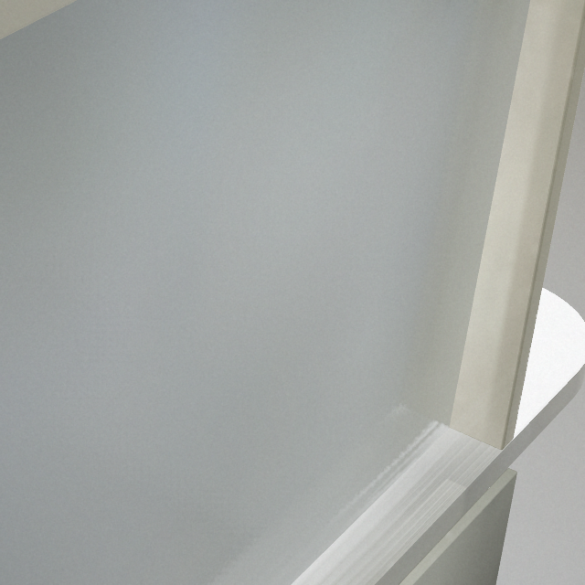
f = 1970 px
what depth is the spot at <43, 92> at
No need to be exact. Roughly 16in from the viewpoint.
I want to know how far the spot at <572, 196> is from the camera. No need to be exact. About 78in from the camera.
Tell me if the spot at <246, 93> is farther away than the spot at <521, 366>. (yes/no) No.
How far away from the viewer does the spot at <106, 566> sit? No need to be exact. The spot at <106, 566> sits about 20in away.
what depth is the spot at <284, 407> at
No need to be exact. Depth: 22in.
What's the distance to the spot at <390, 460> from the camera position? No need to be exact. It's roughly 26in from the lens.
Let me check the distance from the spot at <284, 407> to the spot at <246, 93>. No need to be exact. About 5in.
